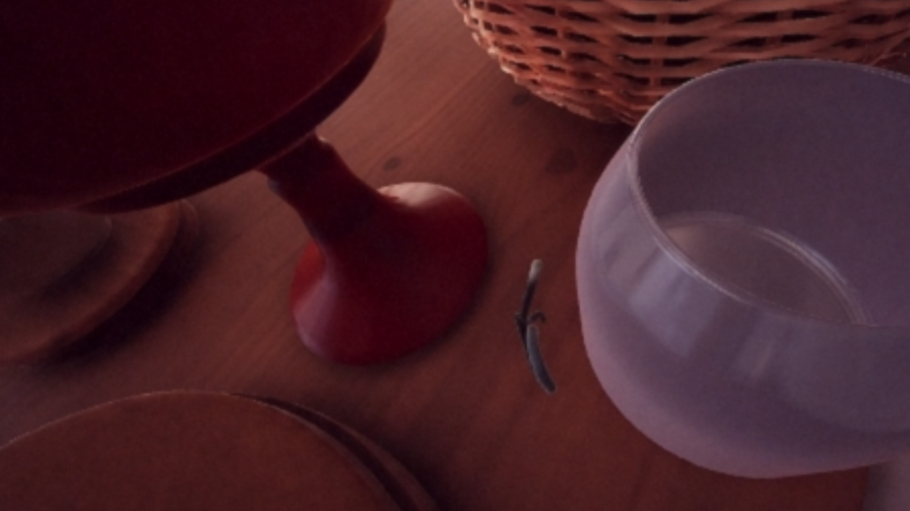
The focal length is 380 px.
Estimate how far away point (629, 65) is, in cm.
11.1
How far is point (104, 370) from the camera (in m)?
0.149
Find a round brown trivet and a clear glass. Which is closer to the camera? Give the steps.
Round brown trivet: pixel (388, 475), depth: about 9.0 cm
Clear glass: pixel (793, 345), depth: about 4.9 cm
Comparison: 4.9 < 9.0
Answer: clear glass
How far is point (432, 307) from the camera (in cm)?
12.8
